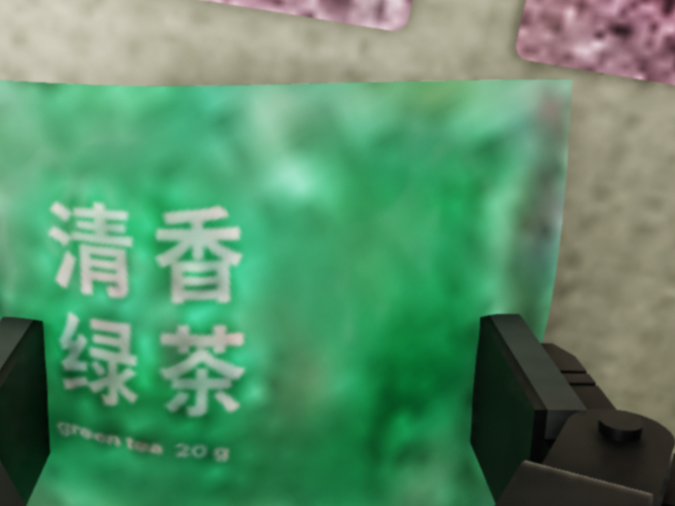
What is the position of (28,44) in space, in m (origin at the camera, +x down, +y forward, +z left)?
(-0.043, 0.187, 0.063)

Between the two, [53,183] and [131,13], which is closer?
[53,183]

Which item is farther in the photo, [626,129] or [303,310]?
[626,129]

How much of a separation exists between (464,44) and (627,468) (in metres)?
0.110

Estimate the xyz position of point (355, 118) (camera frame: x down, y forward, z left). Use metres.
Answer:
(-0.020, 0.138, -0.003)

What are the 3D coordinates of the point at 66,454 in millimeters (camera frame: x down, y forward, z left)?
(32, 144, 43)

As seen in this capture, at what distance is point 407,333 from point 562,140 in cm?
3.8

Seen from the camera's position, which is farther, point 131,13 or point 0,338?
point 131,13

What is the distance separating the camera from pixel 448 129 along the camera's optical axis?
5.54 inches

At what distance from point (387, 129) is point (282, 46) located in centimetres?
5.8

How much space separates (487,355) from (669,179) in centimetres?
8.1

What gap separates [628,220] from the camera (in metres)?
0.203

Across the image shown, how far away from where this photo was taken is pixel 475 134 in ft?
0.464

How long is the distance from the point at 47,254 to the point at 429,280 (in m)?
0.058

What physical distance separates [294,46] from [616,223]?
0.079 meters

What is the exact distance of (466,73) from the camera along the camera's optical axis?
0.630ft

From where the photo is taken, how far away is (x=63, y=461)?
0.145 metres

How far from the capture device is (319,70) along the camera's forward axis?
0.191m

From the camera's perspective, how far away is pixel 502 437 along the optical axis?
0.133 m

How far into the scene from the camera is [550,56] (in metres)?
0.189

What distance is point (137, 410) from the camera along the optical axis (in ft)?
0.453
